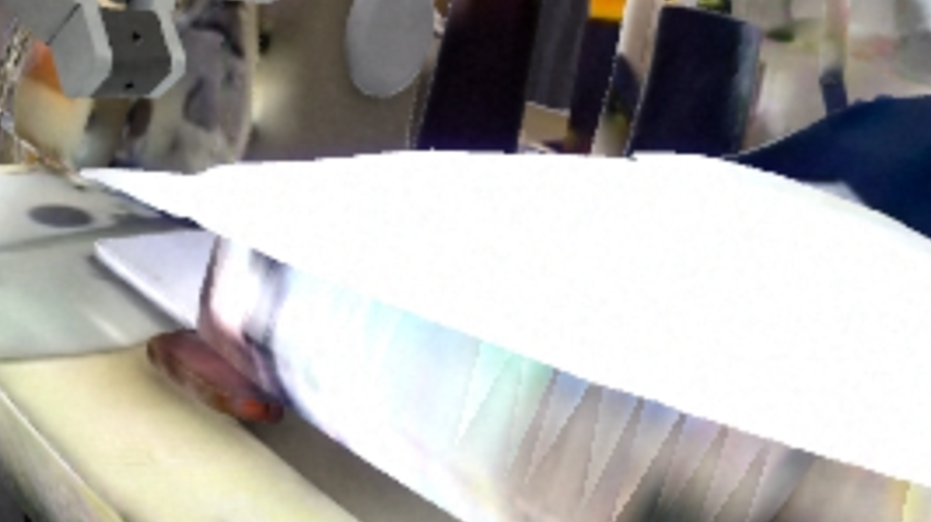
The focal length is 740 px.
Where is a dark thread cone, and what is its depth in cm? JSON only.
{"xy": [505, 1], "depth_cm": 54.6}
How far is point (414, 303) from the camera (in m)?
0.137
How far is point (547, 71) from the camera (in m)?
2.044
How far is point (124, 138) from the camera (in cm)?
36.8
